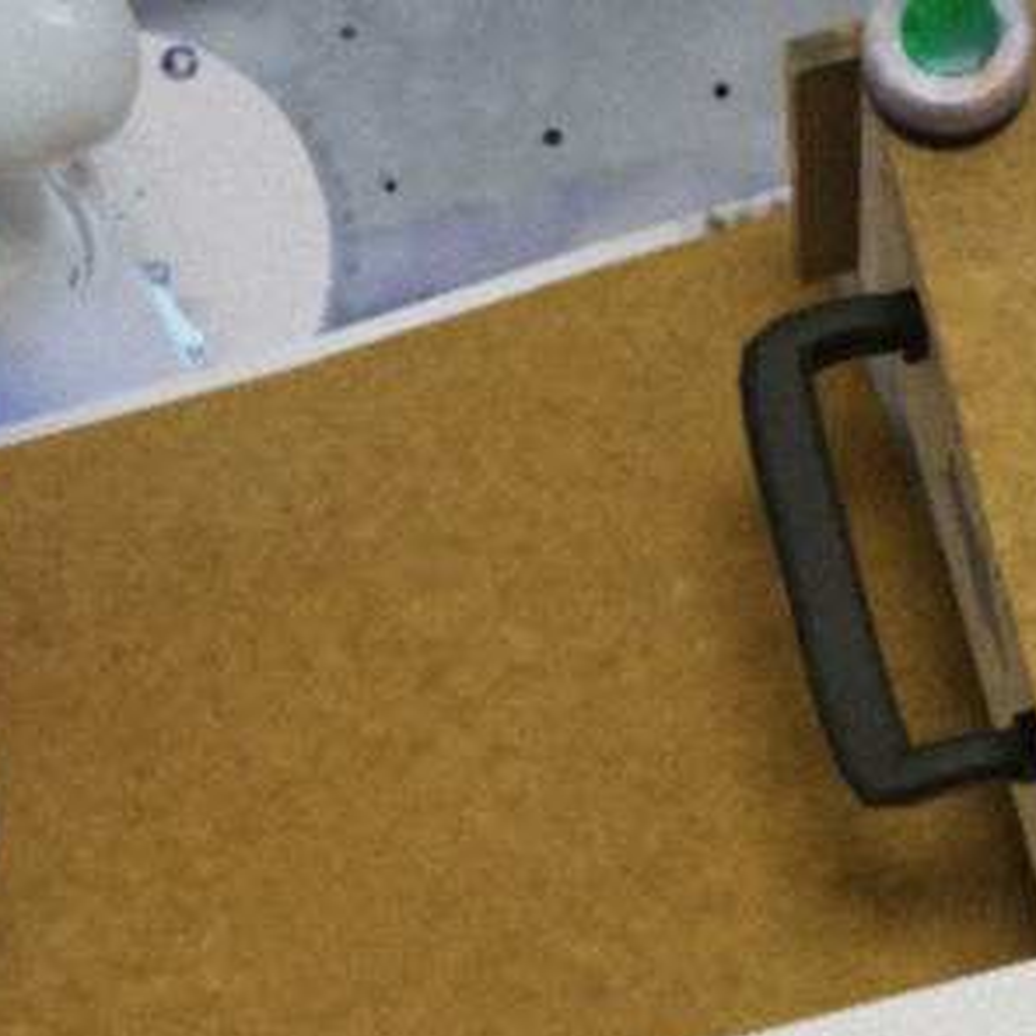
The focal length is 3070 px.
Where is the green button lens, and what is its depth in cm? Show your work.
Pixel: (936, 47)
Edge pixels: (899, 38), (1001, 38)
Apparent size = 1001 - 899 = 102 px
Physical size ≈ 4.0 cm
Depth = focal length * physical size / apparent size = 3070 * 4.0 / 102 = 120.4 cm
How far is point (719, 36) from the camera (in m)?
1.731
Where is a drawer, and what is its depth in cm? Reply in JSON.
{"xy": [852, 712], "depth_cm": 127.2}
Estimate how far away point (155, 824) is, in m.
1.439
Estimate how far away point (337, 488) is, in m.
1.475
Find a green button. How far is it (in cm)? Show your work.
Pixel: (964, 124)
Edge pixels: (861, 75), (1031, 75)
Apparent size = 1031 - 861 = 170 px
Physical size ≈ 6.8 cm
Depth = focal length * physical size / apparent size = 3070 * 6.8 / 170 = 122.8 cm
